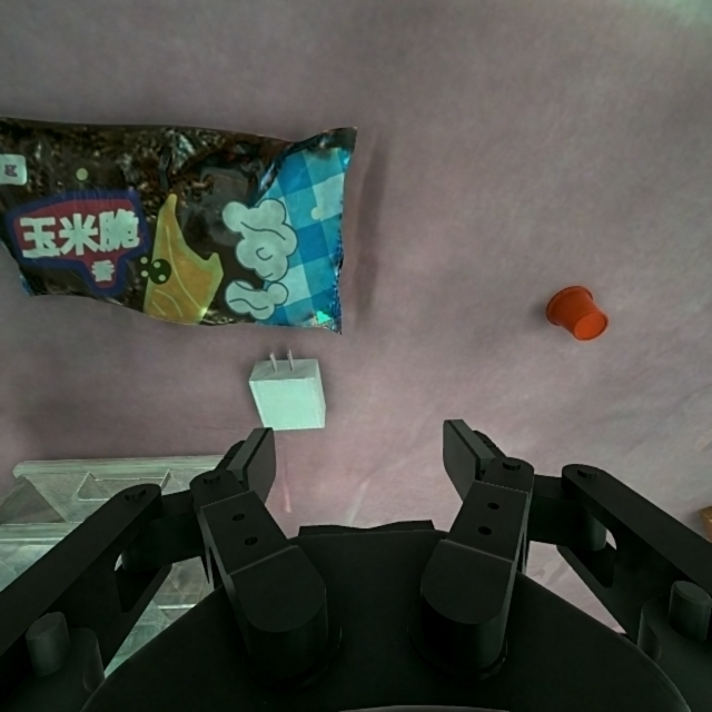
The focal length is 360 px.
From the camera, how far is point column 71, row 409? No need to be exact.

Estimated at 12 in.

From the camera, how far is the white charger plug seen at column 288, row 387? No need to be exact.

Estimated at 10 in.

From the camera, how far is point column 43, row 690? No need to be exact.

Estimated at 2 in.

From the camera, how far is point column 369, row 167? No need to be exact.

Estimated at 8 in.

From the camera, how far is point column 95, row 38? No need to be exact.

Estimated at 6 in.

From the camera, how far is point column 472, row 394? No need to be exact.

Estimated at 12 in.

